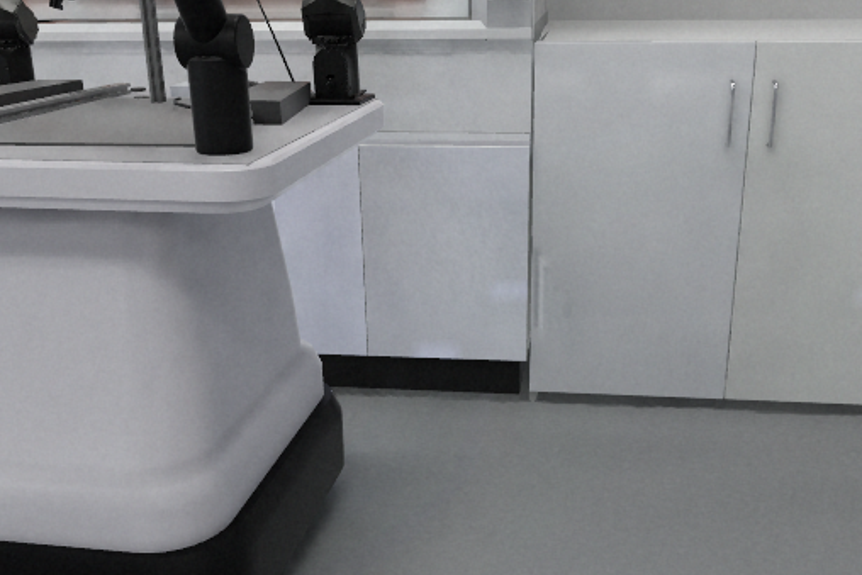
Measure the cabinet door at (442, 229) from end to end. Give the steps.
Physical size ≈ 49.2 cm
Edge pixels: (441, 357), (444, 145)
Size in the image = √((444 − 441)² + (357 − 145)²) = 212 px
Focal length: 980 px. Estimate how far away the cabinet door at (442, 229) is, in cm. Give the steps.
Depth = focal length × physical size ÷ size in the image = 980 × 49.2 ÷ 212 = 227.4 cm
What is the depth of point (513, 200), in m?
2.160
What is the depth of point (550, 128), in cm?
210.7
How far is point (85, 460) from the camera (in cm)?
136.9
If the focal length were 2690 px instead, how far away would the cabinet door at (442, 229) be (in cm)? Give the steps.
Depth = focal length × physical size ÷ size in the image = 2690 × 49.2 ÷ 212 = 624.3 cm
